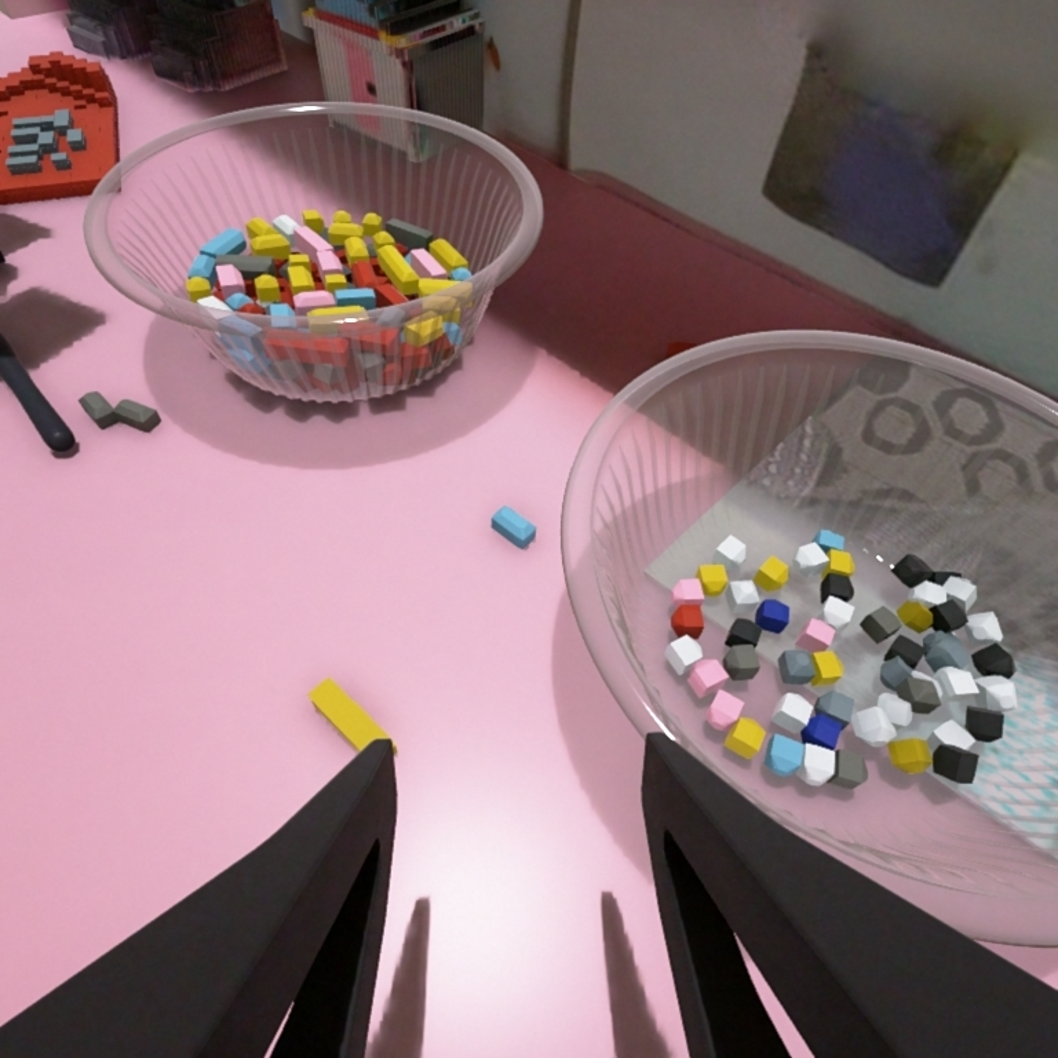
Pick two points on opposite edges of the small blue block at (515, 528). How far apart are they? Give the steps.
Actual span ≈ 1.6 cm
Opposite edges: (494, 513), (532, 541)
Span in the image = √((532 - 494)² + (541 - 513)²) = 47 px
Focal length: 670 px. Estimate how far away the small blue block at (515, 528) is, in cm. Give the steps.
Distance = focal length × actual span / span in the image = 670 × 1.6 / 47 = 22.8 cm
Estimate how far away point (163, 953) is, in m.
0.053
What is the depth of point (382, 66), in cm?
36.7
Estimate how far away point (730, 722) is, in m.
0.184
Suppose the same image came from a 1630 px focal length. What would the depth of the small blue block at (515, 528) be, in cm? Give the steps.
Distance = focal length × actual span / span in the image = 1630 × 1.6 / 47 = 55.5 cm
